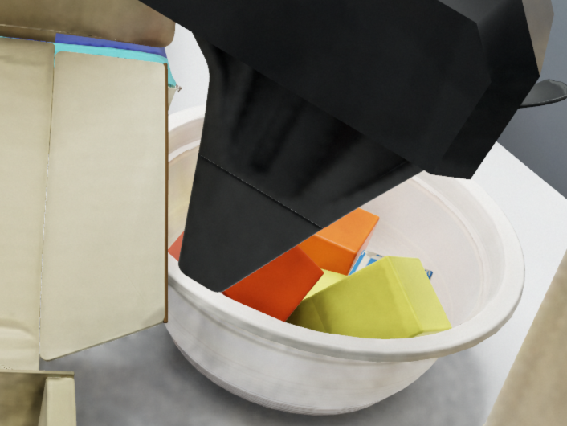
The point at 397,129 — depth?
Answer: About 15.4 centimeters.
Tell me the distance between the point at 397,129 and the point at 72,284.
Answer: About 21.5 centimeters.
If you measured from the camera, would the point at 505,262 or the point at 256,206 be closer?
Answer: The point at 256,206.
How far away from the viewer does the point at 466,114 sit?
Answer: About 15.1 centimeters.
